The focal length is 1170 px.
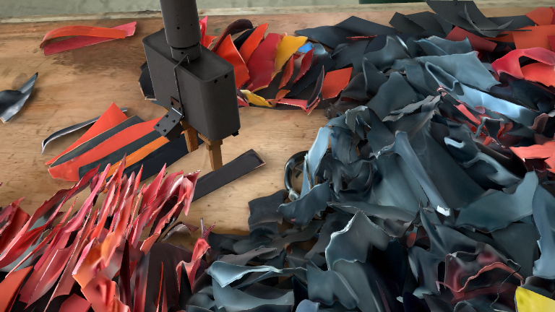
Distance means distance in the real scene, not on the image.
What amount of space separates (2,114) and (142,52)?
0.24 meters

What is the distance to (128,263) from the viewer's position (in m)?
1.27

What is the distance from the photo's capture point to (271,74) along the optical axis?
5.442 ft

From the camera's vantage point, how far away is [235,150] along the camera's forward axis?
1.58m

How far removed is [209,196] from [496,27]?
1.609ft

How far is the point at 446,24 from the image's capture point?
1723 mm

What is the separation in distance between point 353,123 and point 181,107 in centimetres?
21.3

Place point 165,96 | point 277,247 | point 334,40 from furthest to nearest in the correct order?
point 334,40
point 165,96
point 277,247

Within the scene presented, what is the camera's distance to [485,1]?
1.86m

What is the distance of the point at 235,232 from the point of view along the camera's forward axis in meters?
1.44

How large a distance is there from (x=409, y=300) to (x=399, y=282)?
0.113 ft

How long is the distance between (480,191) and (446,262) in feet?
0.48

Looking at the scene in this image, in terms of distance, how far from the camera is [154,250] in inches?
53.84

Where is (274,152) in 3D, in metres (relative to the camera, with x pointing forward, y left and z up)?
(1.568, 0.004, 0.004)

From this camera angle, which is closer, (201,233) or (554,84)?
(201,233)

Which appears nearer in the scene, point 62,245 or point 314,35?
point 62,245

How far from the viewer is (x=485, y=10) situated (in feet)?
5.93

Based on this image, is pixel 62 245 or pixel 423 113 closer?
pixel 62 245

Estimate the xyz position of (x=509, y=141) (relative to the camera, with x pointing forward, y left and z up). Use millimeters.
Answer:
(1503, -299, 18)

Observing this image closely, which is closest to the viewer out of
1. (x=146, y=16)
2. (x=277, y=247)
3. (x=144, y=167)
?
(x=277, y=247)

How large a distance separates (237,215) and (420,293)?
31.2cm

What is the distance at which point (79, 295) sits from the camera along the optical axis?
4.107 ft

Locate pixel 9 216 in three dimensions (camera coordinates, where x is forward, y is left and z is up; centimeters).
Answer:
(143.3, 32.9, -7.4)
